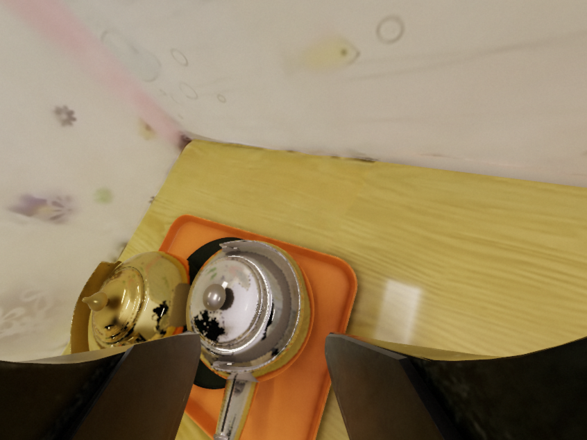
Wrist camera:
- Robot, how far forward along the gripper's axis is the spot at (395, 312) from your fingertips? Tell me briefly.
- Approx. 9.8 centimeters.
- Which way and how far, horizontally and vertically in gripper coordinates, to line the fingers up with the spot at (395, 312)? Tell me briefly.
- You'd move 12.9 centimeters right and 7.9 centimeters down.
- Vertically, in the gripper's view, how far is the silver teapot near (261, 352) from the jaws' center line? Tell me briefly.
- Approximately 7.6 centimeters down.
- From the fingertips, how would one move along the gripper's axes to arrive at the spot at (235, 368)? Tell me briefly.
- 1.9 centimeters left, 8.0 centimeters down and 4.3 centimeters forward, gripper frame.
